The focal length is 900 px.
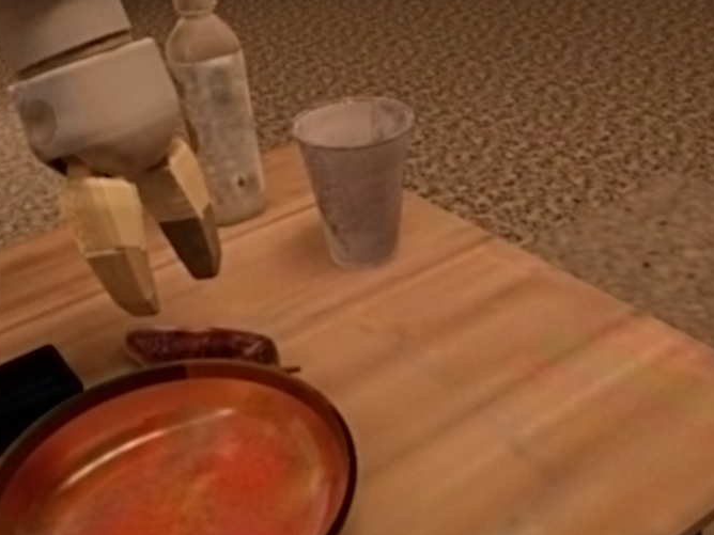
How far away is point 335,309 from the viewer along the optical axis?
70.1 cm

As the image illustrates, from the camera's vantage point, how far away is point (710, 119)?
79.24 inches

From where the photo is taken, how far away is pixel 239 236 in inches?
31.96

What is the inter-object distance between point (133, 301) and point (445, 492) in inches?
9.04

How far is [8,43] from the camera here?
1.740 feet

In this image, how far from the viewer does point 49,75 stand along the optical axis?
1.719ft

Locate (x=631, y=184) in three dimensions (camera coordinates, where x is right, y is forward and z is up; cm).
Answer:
(54.2, 178.7, 16.5)

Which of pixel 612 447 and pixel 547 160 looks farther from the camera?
pixel 547 160

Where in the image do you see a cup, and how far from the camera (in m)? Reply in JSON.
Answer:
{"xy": [369, 129], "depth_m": 0.751}

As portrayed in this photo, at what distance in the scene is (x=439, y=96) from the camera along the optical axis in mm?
2265

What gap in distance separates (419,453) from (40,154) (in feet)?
0.979

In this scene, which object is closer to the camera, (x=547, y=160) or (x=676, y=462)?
(x=676, y=462)

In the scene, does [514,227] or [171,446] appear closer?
[171,446]

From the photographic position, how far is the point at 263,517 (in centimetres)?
51.2

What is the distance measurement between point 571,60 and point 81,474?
2.109 metres

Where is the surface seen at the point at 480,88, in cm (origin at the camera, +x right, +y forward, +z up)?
(31.4, 229.0, 45.7)

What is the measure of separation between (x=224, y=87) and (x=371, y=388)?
0.999 feet

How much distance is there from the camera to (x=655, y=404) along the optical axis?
1.900 ft
